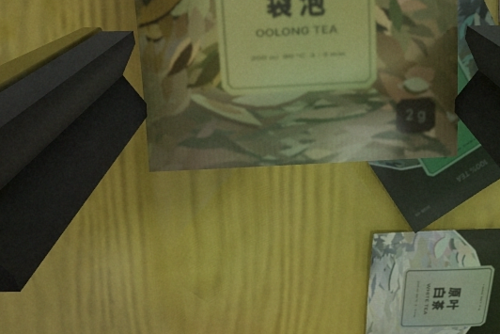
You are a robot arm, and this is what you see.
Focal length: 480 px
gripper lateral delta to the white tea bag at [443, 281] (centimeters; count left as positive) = -8
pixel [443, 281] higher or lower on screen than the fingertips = lower
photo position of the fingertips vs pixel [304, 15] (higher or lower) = lower
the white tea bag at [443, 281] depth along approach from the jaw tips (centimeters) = 7
